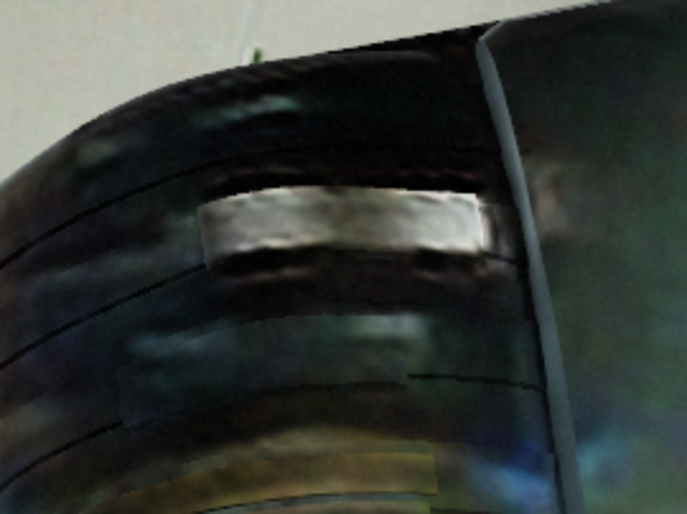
Pixel <3, 489> lies at roughly 36.7 centimeters from the camera.
In camera coordinates, pixel <517, 268> has a depth of 37.0 centimeters.
Pixel <339, 250> sits 36.2 centimeters from the camera.
In this image, the depth of pixel <647, 423> is roughly 34.3 centimeters.
In this image, the depth of pixel <347, 120> is roughly 37.2 centimeters.
Pixel <187, 278> sits 36.3 centimeters from the camera.
Pixel <639, 232> sits 35.4 centimeters from the camera.
